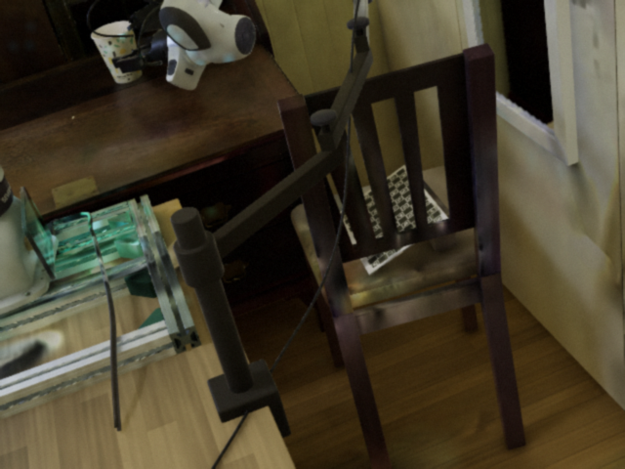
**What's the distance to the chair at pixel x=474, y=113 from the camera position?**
1.45 meters

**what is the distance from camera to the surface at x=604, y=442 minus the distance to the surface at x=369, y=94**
0.53 meters

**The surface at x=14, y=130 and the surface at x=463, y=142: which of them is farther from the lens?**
The surface at x=14, y=130

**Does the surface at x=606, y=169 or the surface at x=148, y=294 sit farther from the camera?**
The surface at x=606, y=169

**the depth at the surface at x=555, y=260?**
2.04 meters

